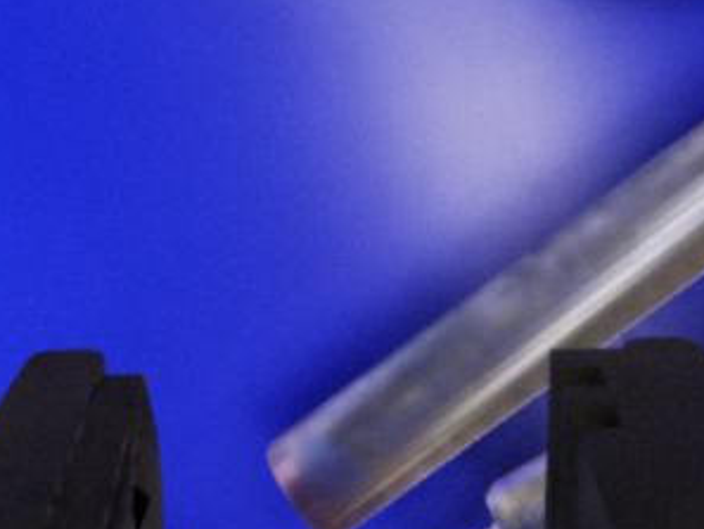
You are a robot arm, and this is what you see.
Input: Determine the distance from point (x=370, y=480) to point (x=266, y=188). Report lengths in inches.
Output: 1.1
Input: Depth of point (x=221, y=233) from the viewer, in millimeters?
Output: 124
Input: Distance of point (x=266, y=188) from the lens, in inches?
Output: 4.9
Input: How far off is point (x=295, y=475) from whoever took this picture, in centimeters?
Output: 12.0
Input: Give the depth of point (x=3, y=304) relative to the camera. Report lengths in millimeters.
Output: 124
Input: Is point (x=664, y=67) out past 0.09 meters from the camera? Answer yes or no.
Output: yes
